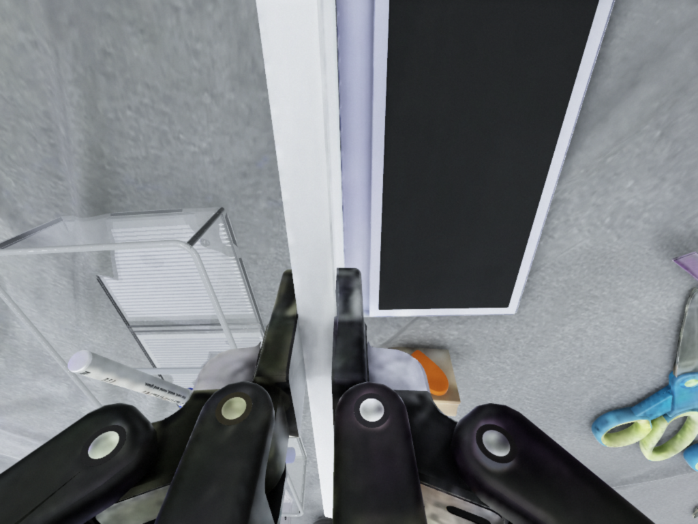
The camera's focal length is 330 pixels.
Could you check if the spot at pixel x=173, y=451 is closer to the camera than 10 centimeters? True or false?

true

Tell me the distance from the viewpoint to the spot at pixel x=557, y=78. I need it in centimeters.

15.5

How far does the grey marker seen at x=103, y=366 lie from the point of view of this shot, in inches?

7.8

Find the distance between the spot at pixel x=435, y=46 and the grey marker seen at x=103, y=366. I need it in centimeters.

24.7

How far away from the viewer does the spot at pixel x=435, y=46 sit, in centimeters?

14.9

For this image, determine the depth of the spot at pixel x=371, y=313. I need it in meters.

0.231

